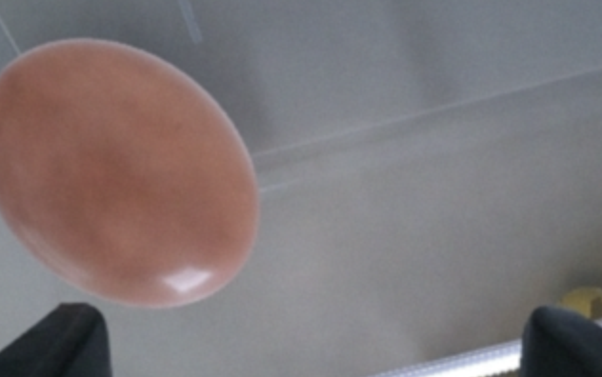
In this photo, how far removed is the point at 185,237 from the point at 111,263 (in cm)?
1.3

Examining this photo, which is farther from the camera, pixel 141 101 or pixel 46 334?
pixel 141 101

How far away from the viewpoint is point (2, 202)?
0.125 metres

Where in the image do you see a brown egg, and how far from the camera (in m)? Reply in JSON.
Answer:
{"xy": [75, 172], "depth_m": 0.119}

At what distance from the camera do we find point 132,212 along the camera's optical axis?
122 mm

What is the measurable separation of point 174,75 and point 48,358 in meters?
0.066

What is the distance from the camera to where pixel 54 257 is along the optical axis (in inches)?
5.03

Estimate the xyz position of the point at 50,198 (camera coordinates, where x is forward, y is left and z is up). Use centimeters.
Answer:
(12.0, 3.9, -0.2)

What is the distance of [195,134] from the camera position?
0.128 m

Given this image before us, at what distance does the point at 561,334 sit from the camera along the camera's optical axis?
8.0 cm

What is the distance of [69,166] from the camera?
0.118m

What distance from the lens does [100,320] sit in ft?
0.293

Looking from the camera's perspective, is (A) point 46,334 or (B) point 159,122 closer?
(A) point 46,334

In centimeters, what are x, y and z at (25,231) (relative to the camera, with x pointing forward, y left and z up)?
(12.6, 4.5, -0.7)

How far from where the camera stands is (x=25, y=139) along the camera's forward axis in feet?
0.390

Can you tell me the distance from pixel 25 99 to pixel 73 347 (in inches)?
2.09

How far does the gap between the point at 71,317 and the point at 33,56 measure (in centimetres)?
5.5
